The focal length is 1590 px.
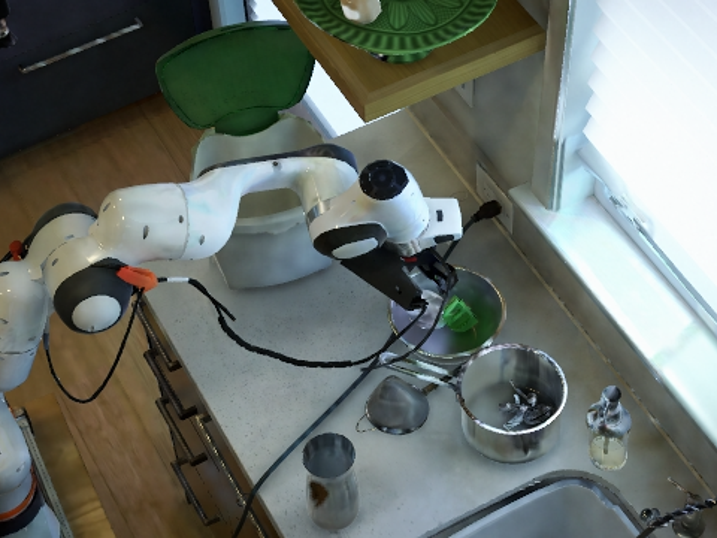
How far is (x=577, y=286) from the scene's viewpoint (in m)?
2.67

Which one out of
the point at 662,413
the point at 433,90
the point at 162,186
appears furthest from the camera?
the point at 662,413

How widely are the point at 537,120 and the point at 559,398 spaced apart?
45.1cm

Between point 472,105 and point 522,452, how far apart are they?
2.107 ft

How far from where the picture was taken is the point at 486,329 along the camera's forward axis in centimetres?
271.3

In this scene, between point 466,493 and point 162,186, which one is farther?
point 466,493

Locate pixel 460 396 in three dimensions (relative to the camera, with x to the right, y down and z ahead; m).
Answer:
(0.162, 0.202, 2.519)

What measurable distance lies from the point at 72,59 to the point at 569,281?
6.024 feet

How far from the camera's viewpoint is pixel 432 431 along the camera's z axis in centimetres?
260.6

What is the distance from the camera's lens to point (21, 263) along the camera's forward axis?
2.25 meters

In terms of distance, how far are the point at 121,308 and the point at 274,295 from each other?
613 mm

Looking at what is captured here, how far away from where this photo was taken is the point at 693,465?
2.54 meters

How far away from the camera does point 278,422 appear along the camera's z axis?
8.628ft

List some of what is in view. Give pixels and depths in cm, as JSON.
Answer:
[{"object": "tall metal cup", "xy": [330, 455], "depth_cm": 246.2}, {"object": "steel pot", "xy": [484, 366], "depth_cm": 259.9}, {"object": "clear soap pump bottle", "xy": [605, 452], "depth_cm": 249.3}, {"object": "small metal strainer", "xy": [398, 413], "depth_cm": 259.3}]

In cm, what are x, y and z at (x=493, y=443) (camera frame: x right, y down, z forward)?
(21.3, 27.4, 251.5)

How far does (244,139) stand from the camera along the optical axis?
2731mm

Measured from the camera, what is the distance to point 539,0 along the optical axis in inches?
95.18

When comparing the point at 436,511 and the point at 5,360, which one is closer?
the point at 5,360
